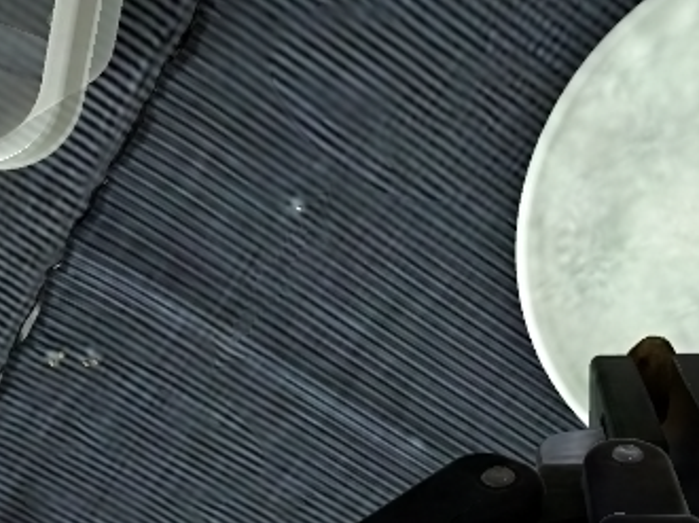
From the camera's point of view, is the surface at (174,346) more than 200 mm away? Yes or no?
=> Yes
Camera-to-surface at (289,485) range in millimetres? Leave out the unit.
=> 256
What is the depth value of the surface at (189,170) in millimetres? Leave out the unit.
=> 231
